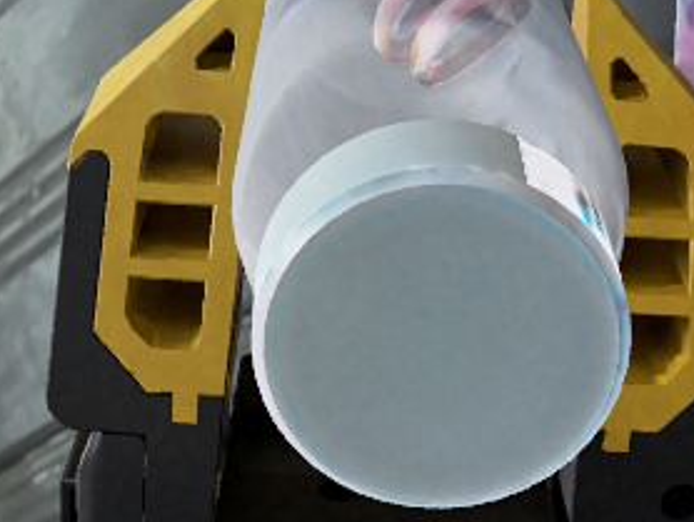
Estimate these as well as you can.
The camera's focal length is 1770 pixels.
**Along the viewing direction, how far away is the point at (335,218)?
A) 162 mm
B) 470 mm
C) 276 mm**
A

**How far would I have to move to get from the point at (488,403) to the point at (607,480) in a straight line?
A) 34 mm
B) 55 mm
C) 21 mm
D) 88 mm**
D

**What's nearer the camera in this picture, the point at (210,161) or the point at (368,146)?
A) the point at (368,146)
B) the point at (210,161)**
A

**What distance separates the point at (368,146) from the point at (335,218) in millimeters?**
11 mm

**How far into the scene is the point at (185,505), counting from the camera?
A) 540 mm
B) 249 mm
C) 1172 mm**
B

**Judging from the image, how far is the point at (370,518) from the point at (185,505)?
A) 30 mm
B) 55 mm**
A

